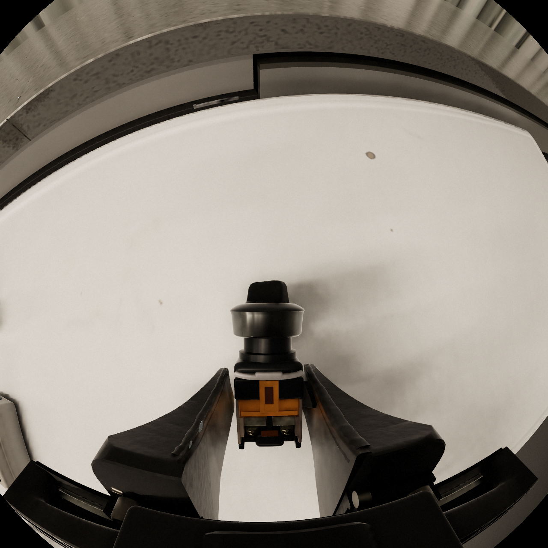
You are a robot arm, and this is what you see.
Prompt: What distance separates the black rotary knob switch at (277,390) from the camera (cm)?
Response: 8.8cm

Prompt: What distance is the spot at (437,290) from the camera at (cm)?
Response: 16.0cm

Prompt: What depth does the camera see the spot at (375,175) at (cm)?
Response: 17.6cm

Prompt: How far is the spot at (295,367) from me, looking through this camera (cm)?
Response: 9.1cm

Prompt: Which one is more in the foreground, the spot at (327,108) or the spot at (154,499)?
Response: the spot at (154,499)

